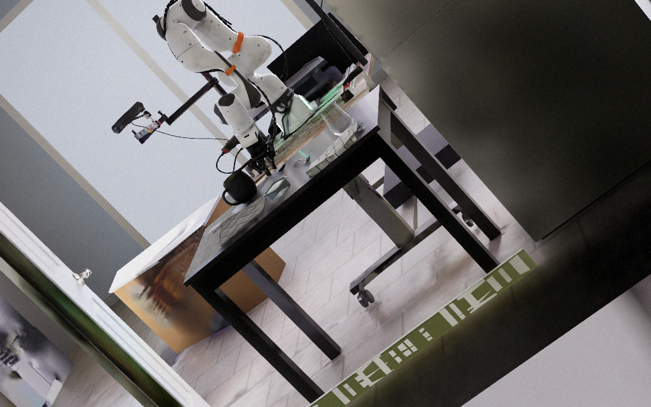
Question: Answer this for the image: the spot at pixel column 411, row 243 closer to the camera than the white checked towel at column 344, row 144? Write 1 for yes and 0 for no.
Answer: 0

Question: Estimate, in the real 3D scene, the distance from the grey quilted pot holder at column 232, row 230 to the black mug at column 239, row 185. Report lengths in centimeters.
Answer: 28 centimetres

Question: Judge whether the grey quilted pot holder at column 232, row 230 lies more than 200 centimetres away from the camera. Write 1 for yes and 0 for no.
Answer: 1

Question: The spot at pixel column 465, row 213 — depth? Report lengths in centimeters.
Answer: 439 centimetres

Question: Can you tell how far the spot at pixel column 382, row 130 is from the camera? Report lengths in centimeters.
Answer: 370 centimetres

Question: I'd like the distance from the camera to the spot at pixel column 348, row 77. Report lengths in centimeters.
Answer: 428 centimetres

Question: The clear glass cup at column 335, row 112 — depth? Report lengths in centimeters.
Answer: 375 centimetres

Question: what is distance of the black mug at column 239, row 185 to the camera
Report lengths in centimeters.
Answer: 407 centimetres

